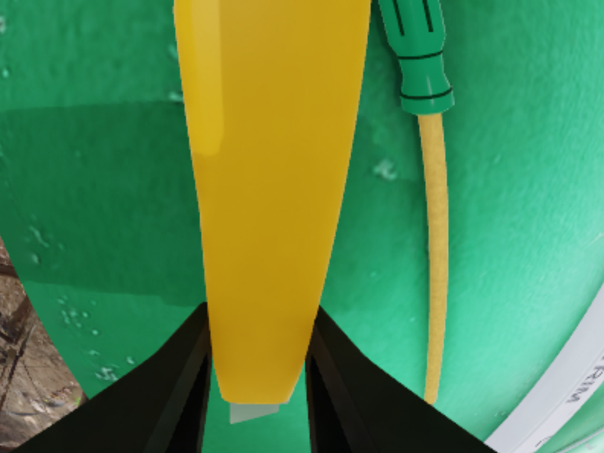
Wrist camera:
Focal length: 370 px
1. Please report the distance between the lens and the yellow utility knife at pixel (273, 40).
0.056 m.
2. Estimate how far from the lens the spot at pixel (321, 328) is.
0.088 m.
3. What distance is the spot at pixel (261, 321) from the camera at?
0.090 m.
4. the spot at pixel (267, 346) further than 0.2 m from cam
No.
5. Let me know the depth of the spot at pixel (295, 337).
0.095 m.
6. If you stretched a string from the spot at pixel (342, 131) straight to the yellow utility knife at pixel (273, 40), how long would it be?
0.021 m.
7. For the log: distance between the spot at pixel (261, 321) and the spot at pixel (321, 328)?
0.015 m.
